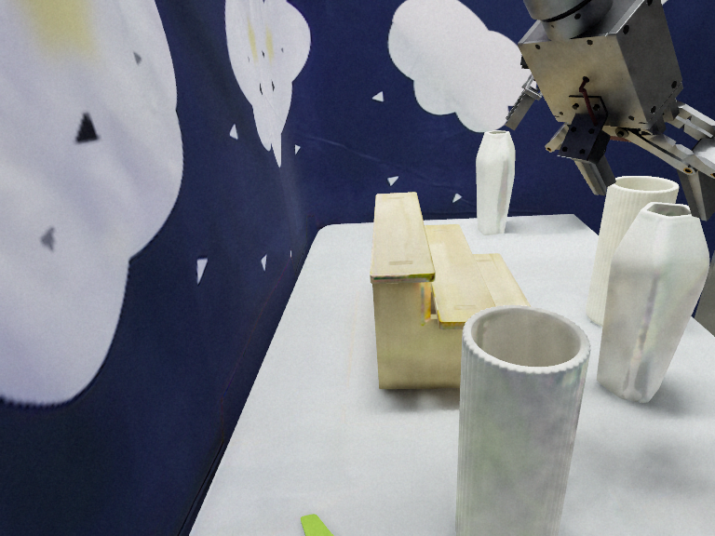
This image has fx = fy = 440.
Query: Looking at this photo, what's the depth of the light wooden tiered shelf seen at 397,253?
Result: 19.4 in
Query: camera to the surface at 337,255 distance pls
Result: 36.7 in
Query: Which one is closer to the lens, the white faceted vase seen at 489,167 or the surface at 640,69, in this image?
Result: the surface at 640,69
Query: How far do you reckon the white cylindrical vase seen at 527,373 is from the white faceted vase seen at 489,167?
Result: 28.6 in
Query: Given the surface at 370,427 and the white cylindrical vase seen at 527,373, return the one closer to the camera.
Result: the white cylindrical vase seen at 527,373
Query: The surface at 356,246 closer than 50 in to the lens?
Result: yes
